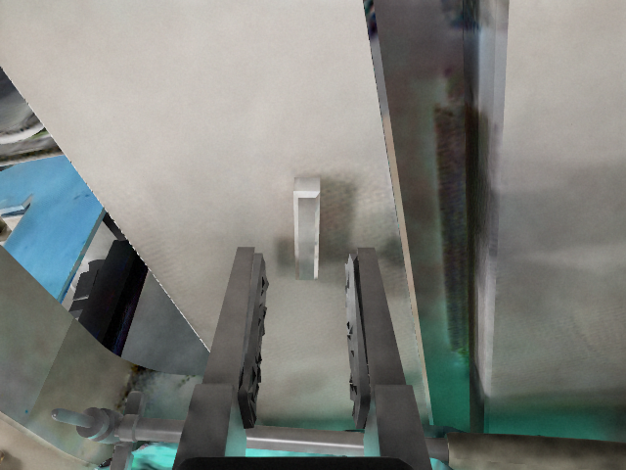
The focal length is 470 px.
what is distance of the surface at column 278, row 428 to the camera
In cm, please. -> ~19.9 centimetres
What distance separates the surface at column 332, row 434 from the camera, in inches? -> ~7.7 inches
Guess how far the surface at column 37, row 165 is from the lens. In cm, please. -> ~113.4 centimetres
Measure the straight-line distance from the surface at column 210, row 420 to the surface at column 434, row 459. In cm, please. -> ~13.8 centimetres
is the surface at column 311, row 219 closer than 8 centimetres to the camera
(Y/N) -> N
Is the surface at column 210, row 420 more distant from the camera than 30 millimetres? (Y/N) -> Y
